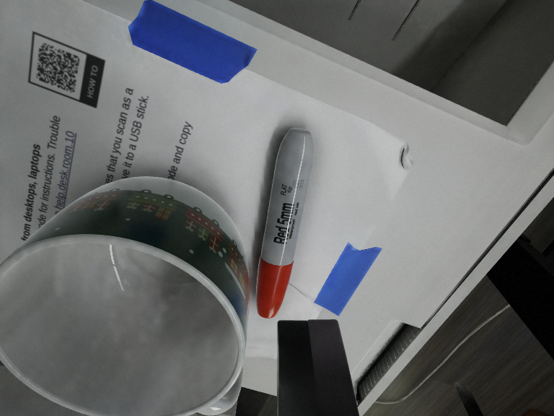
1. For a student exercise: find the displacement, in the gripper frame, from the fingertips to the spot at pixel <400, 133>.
right by 2.6 inches / up by 1.1 inches / forward by 5.8 inches
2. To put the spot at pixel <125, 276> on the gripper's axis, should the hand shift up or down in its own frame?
down
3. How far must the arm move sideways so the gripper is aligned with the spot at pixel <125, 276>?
left by 4.3 inches
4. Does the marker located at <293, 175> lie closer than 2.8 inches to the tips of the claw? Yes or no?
no
